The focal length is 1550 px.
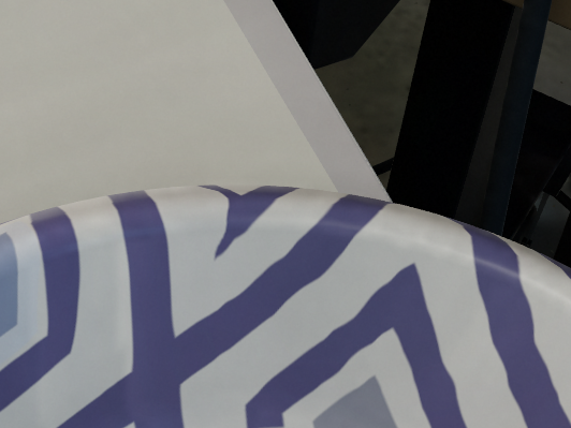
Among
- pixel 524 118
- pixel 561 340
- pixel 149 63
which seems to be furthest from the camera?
pixel 524 118

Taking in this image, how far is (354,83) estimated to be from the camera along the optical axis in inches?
62.21

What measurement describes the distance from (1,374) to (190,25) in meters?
0.13

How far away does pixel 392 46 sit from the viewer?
5.322ft

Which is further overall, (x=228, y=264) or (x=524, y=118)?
(x=524, y=118)

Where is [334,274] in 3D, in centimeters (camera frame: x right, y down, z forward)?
(0.6, 0.8, 20.0)

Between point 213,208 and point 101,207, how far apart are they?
0.046 ft

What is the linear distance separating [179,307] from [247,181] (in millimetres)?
84

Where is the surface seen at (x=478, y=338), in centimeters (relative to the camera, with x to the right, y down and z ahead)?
(2.5, 1.6, 20.1)

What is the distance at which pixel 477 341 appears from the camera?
0.20 m

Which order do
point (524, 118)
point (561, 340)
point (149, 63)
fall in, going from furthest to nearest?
1. point (524, 118)
2. point (149, 63)
3. point (561, 340)

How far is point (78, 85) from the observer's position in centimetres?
29.3

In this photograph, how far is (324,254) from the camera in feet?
0.65

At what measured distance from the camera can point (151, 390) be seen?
0.675 feet

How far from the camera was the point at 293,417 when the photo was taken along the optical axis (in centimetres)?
21.2

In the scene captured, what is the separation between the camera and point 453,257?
19.7 centimetres

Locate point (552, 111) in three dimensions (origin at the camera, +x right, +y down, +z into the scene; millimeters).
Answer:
(237, -92, 1375)

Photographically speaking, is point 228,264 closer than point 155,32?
Yes

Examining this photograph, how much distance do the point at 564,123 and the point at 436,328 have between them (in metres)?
1.19

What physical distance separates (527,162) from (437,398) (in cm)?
113.9

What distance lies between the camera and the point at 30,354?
0.19 m

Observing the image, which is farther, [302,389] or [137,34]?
[137,34]

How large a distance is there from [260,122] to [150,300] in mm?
99
